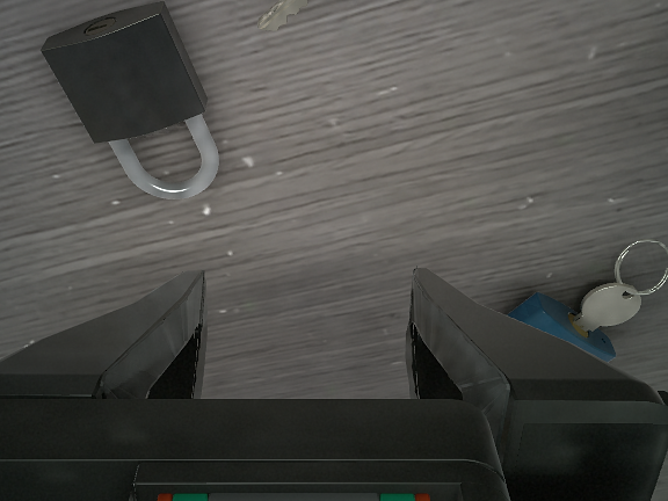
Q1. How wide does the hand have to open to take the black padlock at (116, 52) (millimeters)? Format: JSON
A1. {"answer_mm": 32}

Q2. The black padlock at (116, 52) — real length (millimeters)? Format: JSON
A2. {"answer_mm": 53}

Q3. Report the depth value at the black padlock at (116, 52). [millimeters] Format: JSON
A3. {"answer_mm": 185}

